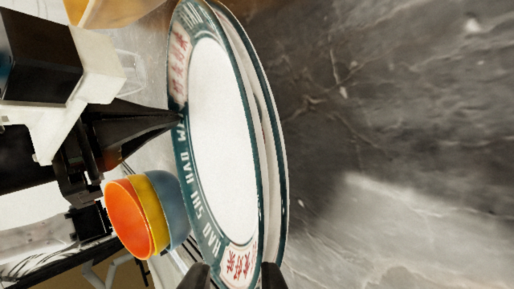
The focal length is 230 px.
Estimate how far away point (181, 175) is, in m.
0.254
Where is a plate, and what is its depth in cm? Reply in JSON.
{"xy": [238, 244], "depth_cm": 16.3}
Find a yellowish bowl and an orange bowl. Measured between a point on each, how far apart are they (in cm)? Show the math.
Yellowish bowl: pixel (152, 219), depth ~ 27.1 cm
Orange bowl: pixel (129, 229), depth ~ 34.4 cm
Gap in the image plane ~ 7.8 cm
Depth gap = 34.4 - 27.1 = 7.3 cm
Total distance = sqrt(gap in the image plane**2 + depth gap**2) = sqrt(7.8**2 + 7.3**2) = 10.7 cm
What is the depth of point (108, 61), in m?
0.126
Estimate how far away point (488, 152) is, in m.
0.078
